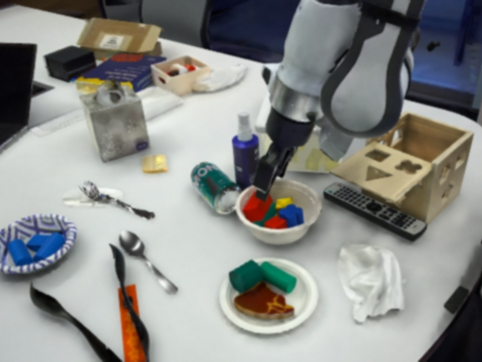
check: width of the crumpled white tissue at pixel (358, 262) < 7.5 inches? yes
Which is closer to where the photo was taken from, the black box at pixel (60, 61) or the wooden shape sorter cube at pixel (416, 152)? wooden shape sorter cube
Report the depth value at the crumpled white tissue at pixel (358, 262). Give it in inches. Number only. 31.4
